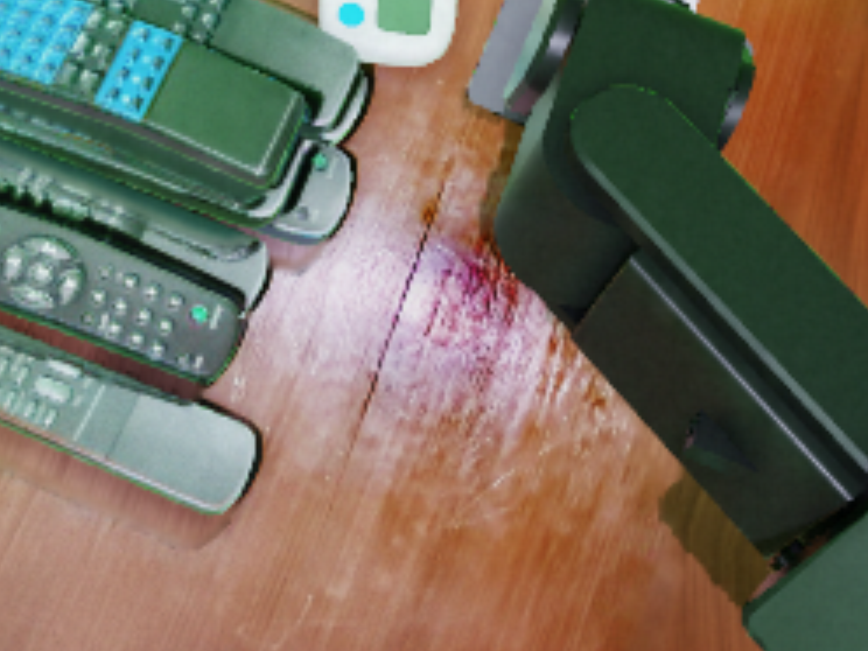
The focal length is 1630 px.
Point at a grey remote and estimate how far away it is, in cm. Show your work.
Position in the image: (162, 460)
Edges: (25, 437), (62, 350)
Span in pixels = √((62 − 25)² + (437 − 350)²) = 95 px
Physical span ≈ 4.1 cm
Depth = focal length × physical span / span in pixels = 1630 × 4.1 / 95 = 70.3 cm
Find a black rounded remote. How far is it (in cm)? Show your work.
Position in the image: (71, 288)
Edges: (10, 312), (43, 220)
Span in pixels = √((43 − 10)² + (312 − 220)²) = 98 px
Physical span ≈ 4.3 cm
Depth = focal length × physical span / span in pixels = 1630 × 4.3 / 98 = 71.5 cm
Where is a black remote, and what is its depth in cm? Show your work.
Position in the image: (19, 19)
Edges: (77, 115), (115, 11)
Span in pixels = √((115 − 77)² + (115 − 11)²) = 111 px
Physical span ≈ 5.1 cm
Depth = focal length × physical span / span in pixels = 1630 × 5.1 / 111 = 74.9 cm
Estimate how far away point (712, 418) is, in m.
0.530
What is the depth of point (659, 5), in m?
0.578
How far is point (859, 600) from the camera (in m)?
0.476
